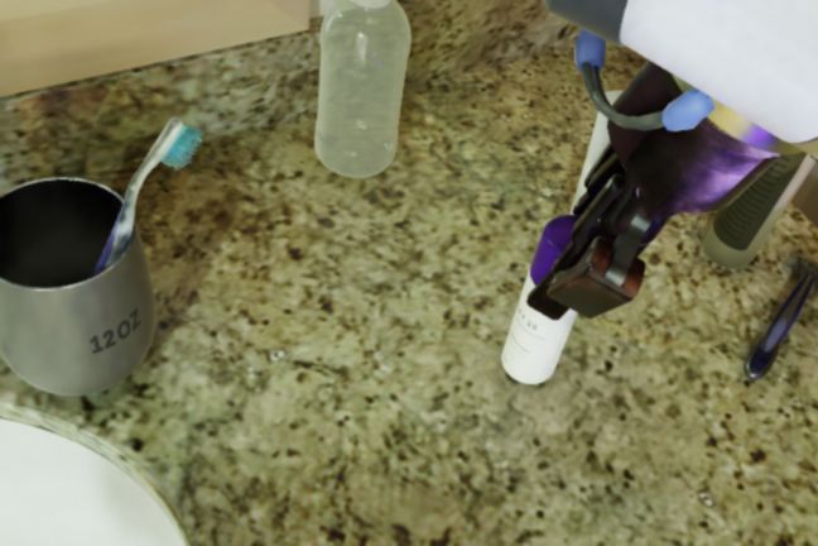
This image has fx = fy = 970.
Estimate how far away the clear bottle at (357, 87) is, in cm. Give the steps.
True size: about 5.7 cm
Opposite edges: (319, 85), (402, 90)
Size in the image = sqrt((402 - 319)^2 + (90 - 85)^2) = 83 px
Distance = focal length * true size / size in the image = 970 * 5.7 / 83 = 66.6 cm
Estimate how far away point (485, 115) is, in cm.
78.7
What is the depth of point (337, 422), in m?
0.583
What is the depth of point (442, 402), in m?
0.605
